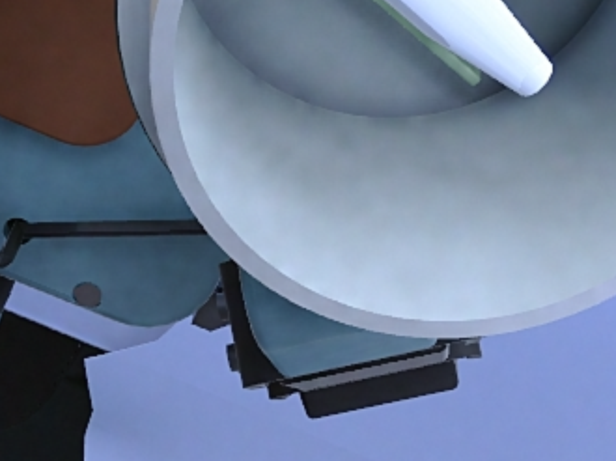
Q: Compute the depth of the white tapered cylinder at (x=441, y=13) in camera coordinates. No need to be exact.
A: Depth: 17 cm.
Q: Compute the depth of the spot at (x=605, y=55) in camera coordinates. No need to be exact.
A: Depth: 17 cm.
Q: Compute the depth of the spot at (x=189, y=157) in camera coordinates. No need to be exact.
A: Depth: 14 cm.
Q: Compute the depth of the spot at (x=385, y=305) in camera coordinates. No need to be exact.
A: Depth: 15 cm.
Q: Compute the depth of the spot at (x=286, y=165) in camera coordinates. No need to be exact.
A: Depth: 16 cm.
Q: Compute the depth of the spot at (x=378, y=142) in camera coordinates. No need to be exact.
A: Depth: 18 cm.
